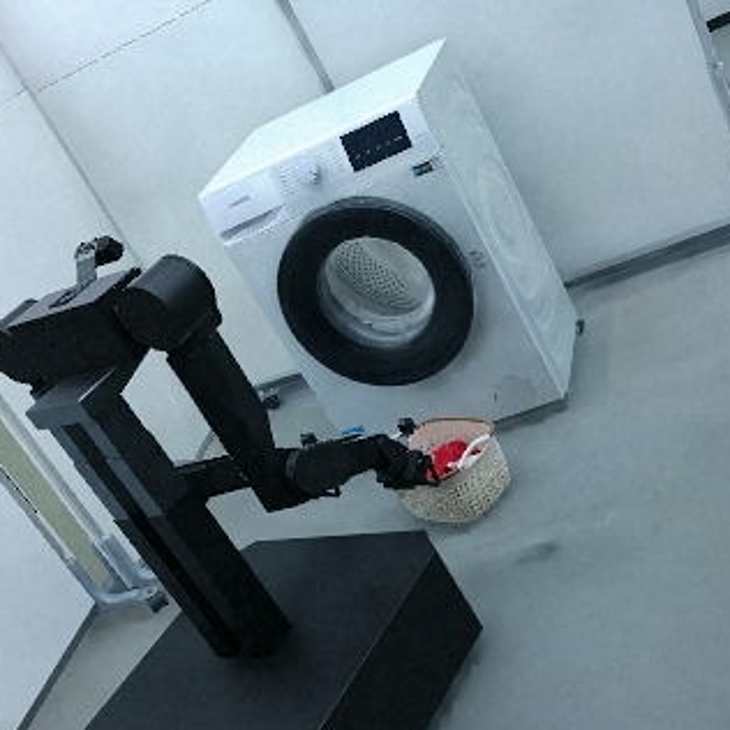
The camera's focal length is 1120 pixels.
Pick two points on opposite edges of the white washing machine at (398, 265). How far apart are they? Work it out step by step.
Actual size ≈ 73.2 cm
Edges: (271, 325), (524, 207)
Apparent size = √((524 - 271)² + (325 - 207)²) = 279 px
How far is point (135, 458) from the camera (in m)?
1.869
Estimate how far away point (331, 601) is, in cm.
211.9
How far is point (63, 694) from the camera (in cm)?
282.9
